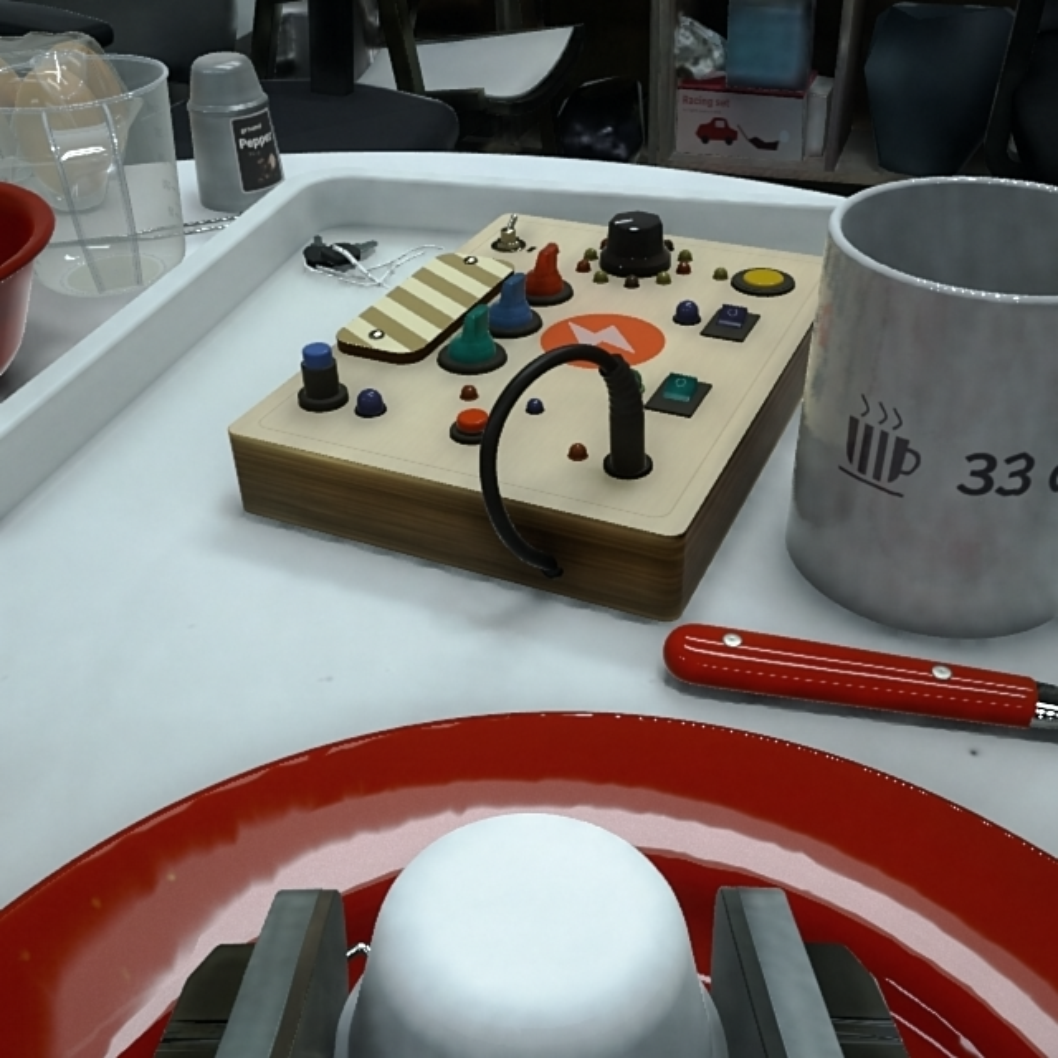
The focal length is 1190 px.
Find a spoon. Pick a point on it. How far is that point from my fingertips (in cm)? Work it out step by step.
Where the fingertips would meet: pixel (529, 956), depth ≈ 13.0 cm
Spoon: pixel (791, 675), depth ≈ 28.9 cm
Ahead = object depth - fingertip depth = 28.9 - 13.0 = 15.9 cm
Right of the fingertips ≈ 6.4 cm
Down from the fingertips ≈ -1.1 cm
Distance = sqrt(ahead^2 + right^2 + down^2) = sqrt(15.9^2 + 6.4^2 + (-1.1)^2) = 17.2 cm
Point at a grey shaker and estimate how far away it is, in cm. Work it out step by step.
Location: (215, 83)
Edges: (192, 137), (272, 127)
Apparent size = sqrt((272 - 192)^2 + (137 - 127)^2) = 81 px
Physical size ≈ 3.9 cm
Depth = focal length * physical size / apparent size = 1190 * 3.9 / 81 = 57.3 cm
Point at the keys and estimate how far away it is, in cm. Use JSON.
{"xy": [321, 250], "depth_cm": 52.4}
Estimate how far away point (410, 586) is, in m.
0.337
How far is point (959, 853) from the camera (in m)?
0.230
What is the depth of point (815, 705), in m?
0.294
